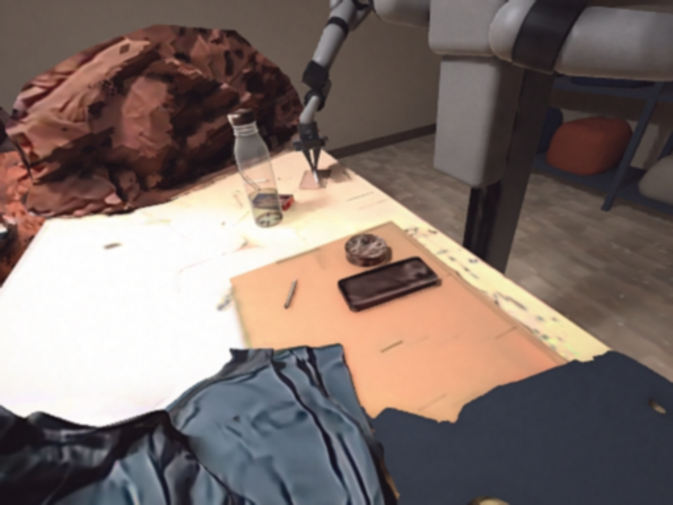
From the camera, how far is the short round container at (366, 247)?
approximately 628 mm
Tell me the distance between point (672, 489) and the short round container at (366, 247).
approximately 473 mm
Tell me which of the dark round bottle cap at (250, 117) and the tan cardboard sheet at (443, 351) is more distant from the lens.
the dark round bottle cap
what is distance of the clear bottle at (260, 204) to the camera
approximately 749 mm
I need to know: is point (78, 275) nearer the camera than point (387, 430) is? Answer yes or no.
no
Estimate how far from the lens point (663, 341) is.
approximately 1422 mm
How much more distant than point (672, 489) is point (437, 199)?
approximately 2392 mm
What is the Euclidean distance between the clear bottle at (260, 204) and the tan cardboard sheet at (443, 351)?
approximately 509 mm
